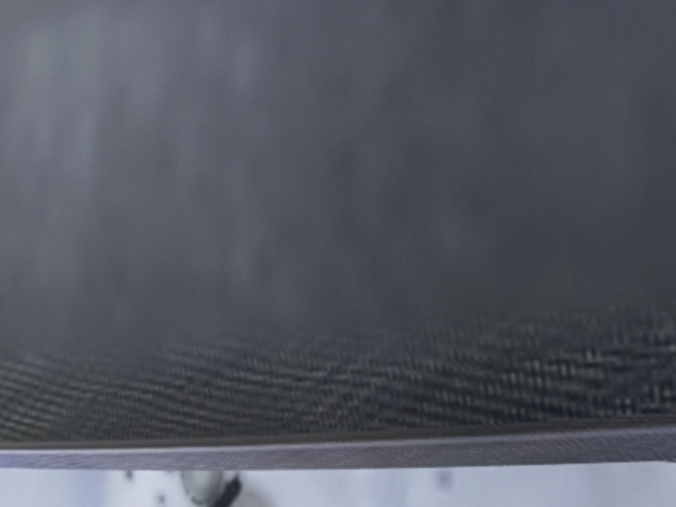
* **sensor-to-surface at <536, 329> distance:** 4 inches.
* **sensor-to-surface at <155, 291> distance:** 5 inches.
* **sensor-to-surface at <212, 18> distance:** 5 inches.
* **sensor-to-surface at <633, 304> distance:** 4 inches.
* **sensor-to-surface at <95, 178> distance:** 5 inches.
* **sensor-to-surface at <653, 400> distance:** 4 inches.
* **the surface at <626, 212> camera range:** 4 inches.
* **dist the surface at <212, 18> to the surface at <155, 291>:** 1 inch.
